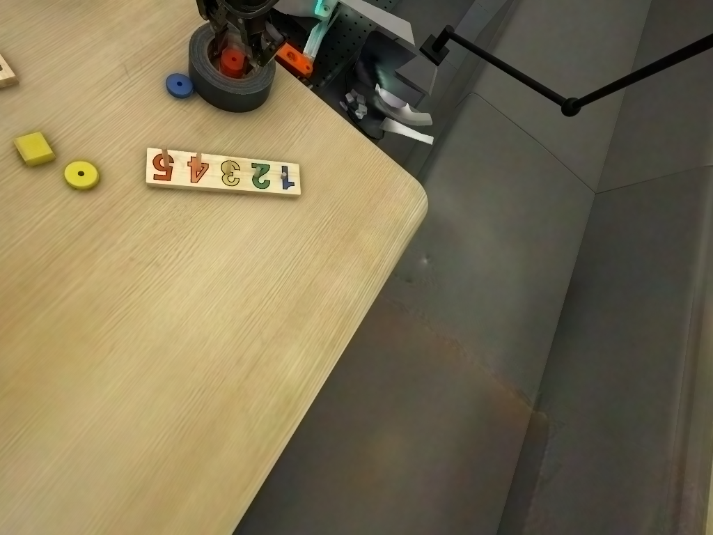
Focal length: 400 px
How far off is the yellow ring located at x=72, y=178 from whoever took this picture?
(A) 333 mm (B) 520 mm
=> B
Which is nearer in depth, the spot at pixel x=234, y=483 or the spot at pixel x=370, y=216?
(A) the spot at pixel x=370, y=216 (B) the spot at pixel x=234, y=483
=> B
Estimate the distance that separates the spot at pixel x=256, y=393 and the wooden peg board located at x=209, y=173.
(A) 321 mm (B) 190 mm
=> A
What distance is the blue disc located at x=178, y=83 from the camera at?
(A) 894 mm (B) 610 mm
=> B
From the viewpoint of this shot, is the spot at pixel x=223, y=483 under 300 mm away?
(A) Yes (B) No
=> B
